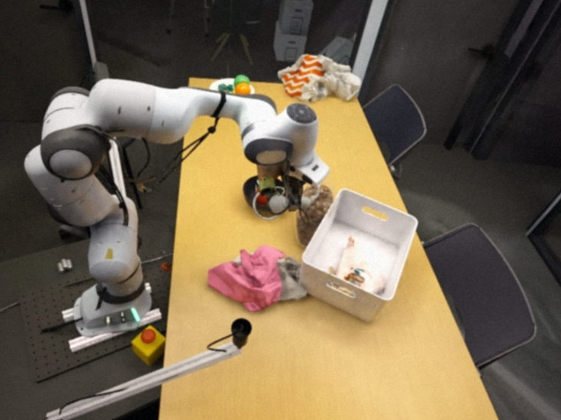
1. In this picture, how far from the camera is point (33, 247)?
Roughly 2.45 metres
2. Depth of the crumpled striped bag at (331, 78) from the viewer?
Roughly 2.11 metres
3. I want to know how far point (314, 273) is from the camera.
Roughly 1.22 metres
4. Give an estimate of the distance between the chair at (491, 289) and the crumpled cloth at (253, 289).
Roughly 0.80 metres
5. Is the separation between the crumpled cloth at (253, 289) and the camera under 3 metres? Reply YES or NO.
YES
